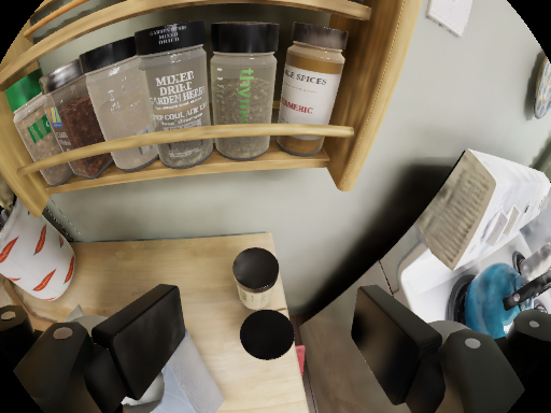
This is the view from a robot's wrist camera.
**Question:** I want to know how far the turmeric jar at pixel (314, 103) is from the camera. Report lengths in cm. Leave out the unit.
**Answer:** 13.8

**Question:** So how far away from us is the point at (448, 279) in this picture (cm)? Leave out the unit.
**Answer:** 32.1

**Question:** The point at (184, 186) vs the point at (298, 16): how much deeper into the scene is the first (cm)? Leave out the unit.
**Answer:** 13.1

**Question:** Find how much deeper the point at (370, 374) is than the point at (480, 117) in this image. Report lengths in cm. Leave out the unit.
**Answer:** 14.1

